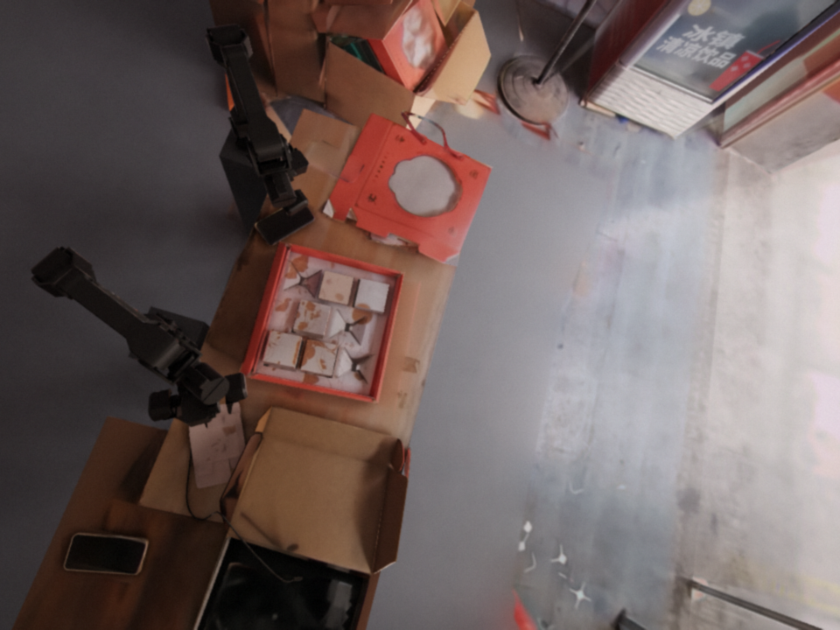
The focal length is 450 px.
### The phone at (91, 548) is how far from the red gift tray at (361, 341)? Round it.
approx. 0.8 meters

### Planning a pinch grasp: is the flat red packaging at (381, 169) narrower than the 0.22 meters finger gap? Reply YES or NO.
NO

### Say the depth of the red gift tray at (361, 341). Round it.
approx. 1.2 meters

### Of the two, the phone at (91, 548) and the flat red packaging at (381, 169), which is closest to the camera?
the phone

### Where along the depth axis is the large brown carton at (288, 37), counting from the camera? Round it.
approx. 1.8 meters

